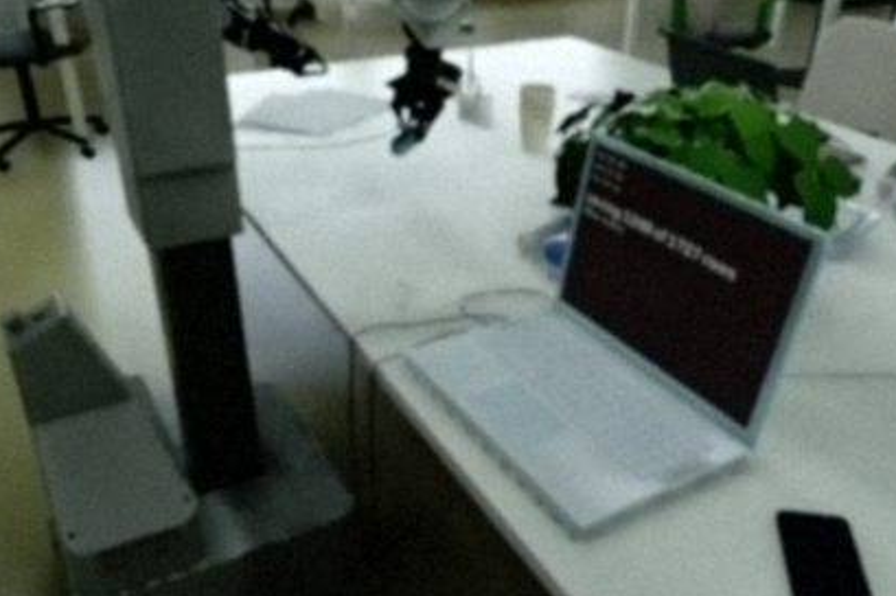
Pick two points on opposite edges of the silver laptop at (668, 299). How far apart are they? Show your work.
Physical size ≈ 38.2 cm
Endpoints: (517, 476), (753, 201)
Apparent size = √((753 − 517)² + (476 − 201)²) = 362 px
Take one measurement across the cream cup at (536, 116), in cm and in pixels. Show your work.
Physical size ≈ 14.8 cm
Endpoints: (536, 83), (536, 155)
Apparent size = 155 − 83 = 72 px
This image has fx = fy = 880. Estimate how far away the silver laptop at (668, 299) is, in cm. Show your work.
Depth = focal length × physical size / apparent size = 880 × 38.2 / 362 = 92.9 cm
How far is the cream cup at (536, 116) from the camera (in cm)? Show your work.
Depth = focal length × physical size / apparent size = 880 × 14.8 / 72 = 180.9 cm
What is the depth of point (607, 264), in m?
1.120
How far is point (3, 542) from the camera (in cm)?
187.2
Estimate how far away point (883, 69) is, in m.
2.512
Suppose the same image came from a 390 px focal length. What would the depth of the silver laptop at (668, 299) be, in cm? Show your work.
Depth = focal length × physical size / apparent size = 390 × 38.2 / 362 = 41.2 cm
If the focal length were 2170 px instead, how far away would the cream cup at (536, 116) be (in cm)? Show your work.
Depth = focal length × physical size / apparent size = 2170 × 14.8 / 72 = 446.1 cm
